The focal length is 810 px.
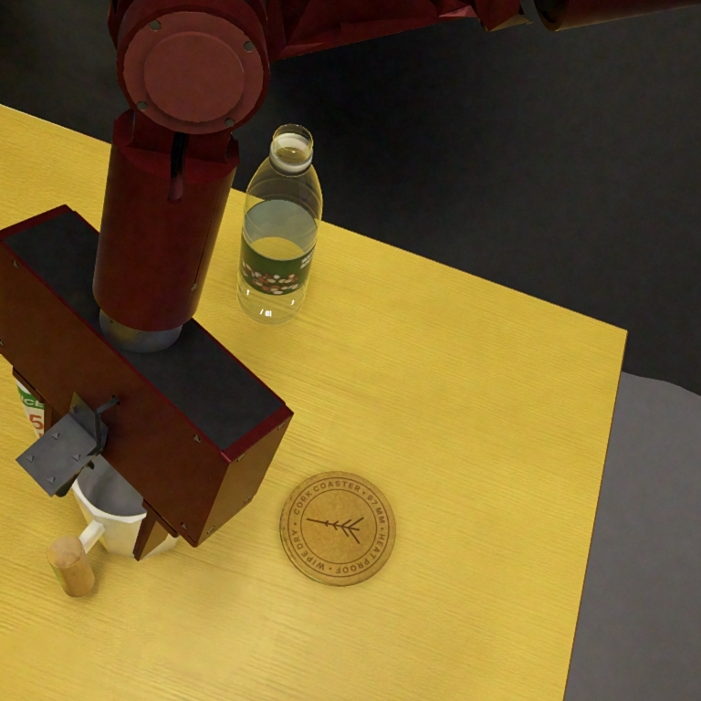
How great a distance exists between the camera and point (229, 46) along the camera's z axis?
0.878 feet

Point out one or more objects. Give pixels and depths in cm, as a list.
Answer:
- round cork coaster (329, 540): 67.6 cm
- clear water bottle (290, 237): 64.3 cm

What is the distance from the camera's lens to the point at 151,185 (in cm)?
29.2

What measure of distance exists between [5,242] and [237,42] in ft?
0.582

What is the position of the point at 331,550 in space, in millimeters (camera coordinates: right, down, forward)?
(-15, 166, 672)

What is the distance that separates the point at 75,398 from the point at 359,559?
33.8 centimetres

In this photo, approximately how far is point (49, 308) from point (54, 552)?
0.762 ft

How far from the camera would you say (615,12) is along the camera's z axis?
298mm

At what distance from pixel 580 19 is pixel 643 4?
0.023 meters

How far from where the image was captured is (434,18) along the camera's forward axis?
0.304 m

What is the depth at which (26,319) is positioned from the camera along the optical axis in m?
0.401

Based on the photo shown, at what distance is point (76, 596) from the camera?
1.983 feet

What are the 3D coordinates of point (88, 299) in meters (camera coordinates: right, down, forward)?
(-0.121, -0.023, 0.376)

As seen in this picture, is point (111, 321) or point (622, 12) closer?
point (622, 12)

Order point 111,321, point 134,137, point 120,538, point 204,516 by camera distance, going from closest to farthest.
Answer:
1. point 134,137
2. point 111,321
3. point 204,516
4. point 120,538

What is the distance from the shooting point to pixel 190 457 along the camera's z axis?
1.194 feet

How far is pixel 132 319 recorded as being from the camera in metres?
0.343

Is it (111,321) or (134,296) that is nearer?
(134,296)
